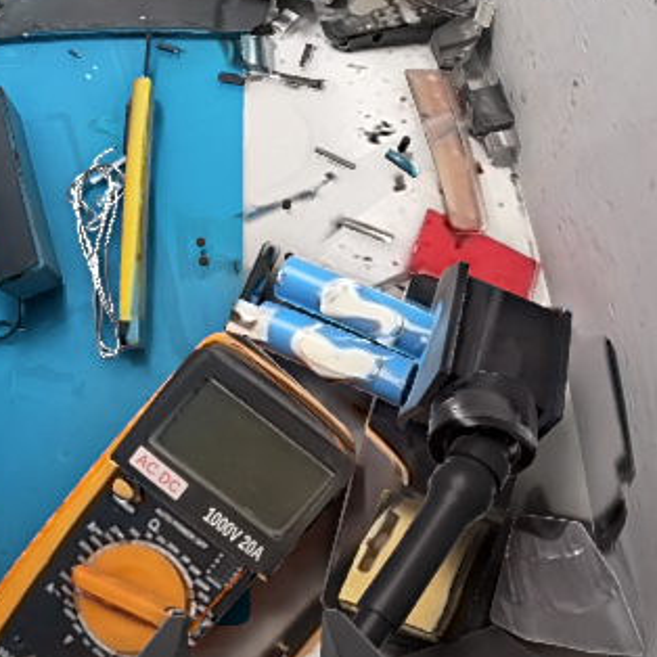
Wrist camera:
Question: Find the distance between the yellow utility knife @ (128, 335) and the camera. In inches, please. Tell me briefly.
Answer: It's roughly 10.7 inches from the lens.

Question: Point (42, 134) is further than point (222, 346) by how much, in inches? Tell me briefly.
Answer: Point (42, 134) is farther by 1.6 inches.

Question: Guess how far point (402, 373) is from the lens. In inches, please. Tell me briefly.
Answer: Depth: 10.5 inches.

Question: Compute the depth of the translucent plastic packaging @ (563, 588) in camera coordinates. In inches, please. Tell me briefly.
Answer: Roughly 10.1 inches from the viewpoint.

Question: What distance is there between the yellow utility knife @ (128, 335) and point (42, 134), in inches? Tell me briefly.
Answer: approx 4.5 inches

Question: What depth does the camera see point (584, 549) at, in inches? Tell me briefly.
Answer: 10.1 inches from the camera.

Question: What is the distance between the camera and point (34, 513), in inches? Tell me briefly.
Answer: Its depth is about 10.7 inches.

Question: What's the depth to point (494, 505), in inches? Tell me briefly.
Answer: I'd say 11.2 inches.

